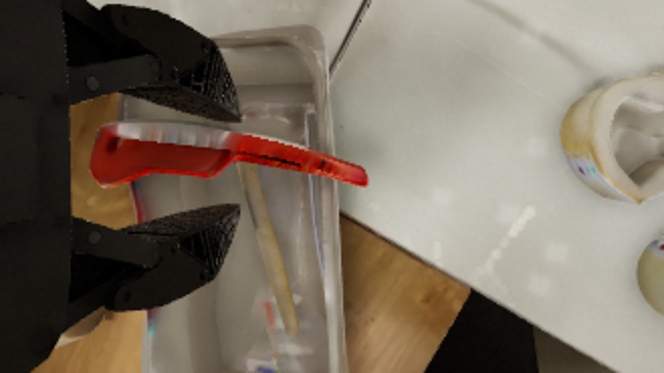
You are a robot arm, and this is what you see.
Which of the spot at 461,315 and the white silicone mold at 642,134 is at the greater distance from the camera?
The spot at 461,315.
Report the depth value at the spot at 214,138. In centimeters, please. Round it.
20 centimetres.
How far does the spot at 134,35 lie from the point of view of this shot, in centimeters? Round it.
11 centimetres.
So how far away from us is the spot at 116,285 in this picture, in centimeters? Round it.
11 centimetres.
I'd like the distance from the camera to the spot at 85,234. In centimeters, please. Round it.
9 centimetres.
